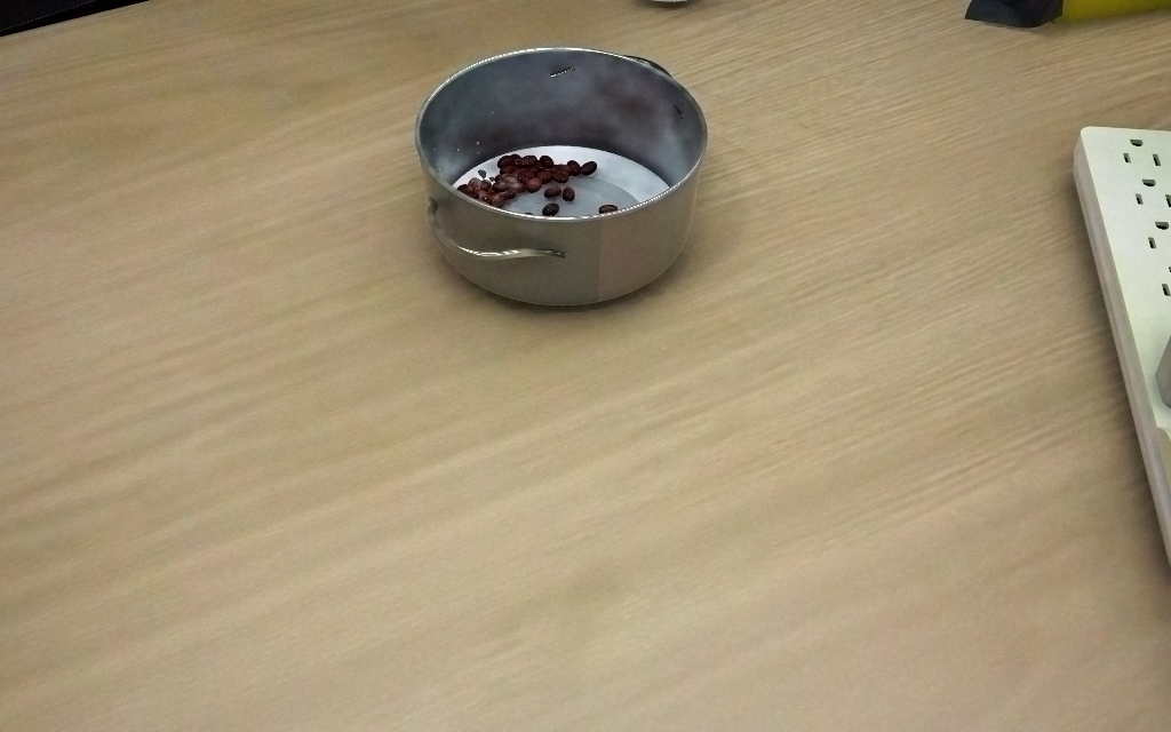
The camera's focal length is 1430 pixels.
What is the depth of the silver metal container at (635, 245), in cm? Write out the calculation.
True span ≈ 11.0 cm
Edge pixels: (423, 176), (699, 176)
Span in pixels = 699 - 423 = 276 px
Distance from the camera = focal length · true span / span in pixels = 1430 · 11.0 / 276 = 57.0 cm
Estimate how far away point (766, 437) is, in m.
0.542
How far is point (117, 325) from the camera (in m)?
0.578
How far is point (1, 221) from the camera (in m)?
0.624
